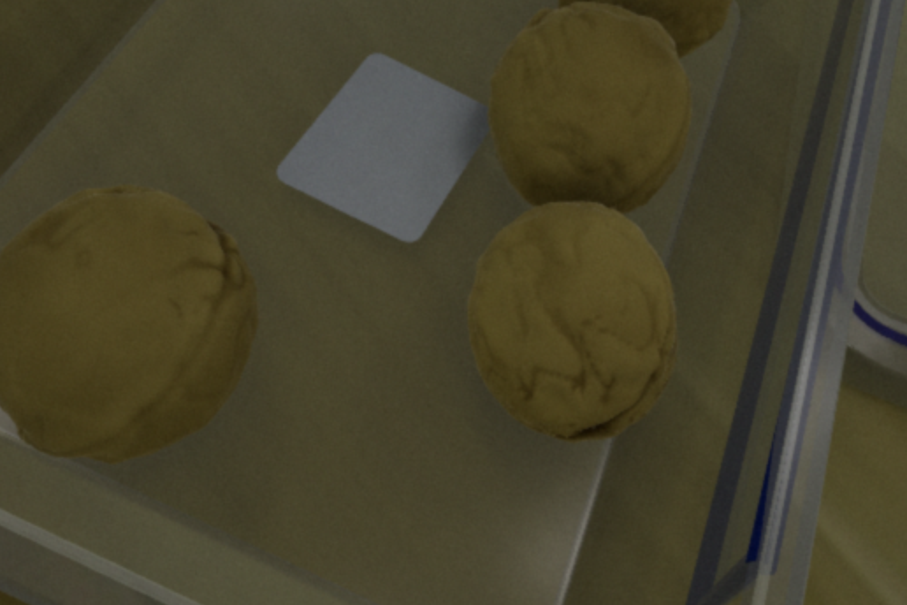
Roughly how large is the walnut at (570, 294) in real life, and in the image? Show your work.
True size ≈ 3.9 cm
Opposite edges: (564, 202), (580, 441)
Size in pixels = sqrt((580 - 564)^2 + (441 - 202)^2) = 240 px
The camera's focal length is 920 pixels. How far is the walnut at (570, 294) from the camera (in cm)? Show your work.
Distance from the camera = focal length * true size / size in pixels = 920 * 3.9 / 240 = 14.9 cm
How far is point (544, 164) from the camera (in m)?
0.163
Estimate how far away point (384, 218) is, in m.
0.177
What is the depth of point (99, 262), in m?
0.118
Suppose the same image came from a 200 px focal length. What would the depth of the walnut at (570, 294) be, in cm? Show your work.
Distance from the camera = focal length * true size / size in pixels = 200 * 3.9 / 240 = 3.2 cm
